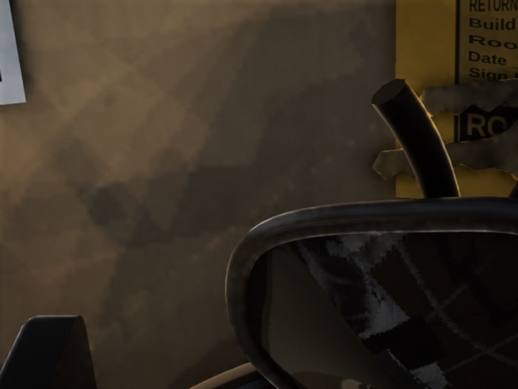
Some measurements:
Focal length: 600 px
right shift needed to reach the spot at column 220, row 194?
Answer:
No
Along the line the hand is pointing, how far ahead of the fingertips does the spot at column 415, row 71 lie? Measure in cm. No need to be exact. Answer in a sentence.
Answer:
Along the gripper's pointing direction, the spot at column 415, row 71 lies ahead of the fingertips by 10 cm.
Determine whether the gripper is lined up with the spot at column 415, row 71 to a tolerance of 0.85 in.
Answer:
No
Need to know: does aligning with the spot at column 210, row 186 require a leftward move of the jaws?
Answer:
Yes
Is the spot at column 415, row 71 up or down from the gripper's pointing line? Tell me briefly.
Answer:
Move up.
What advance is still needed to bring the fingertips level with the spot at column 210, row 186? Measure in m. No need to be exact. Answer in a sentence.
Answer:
Counting only the direction the gripper points, the spot at column 210, row 186 is ahead of the jaw tips by 0.07 m.
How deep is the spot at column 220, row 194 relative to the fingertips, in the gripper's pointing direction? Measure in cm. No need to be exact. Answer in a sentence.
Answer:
The approach depth from the fingertips to the spot at column 220, row 194 is about 7 cm.
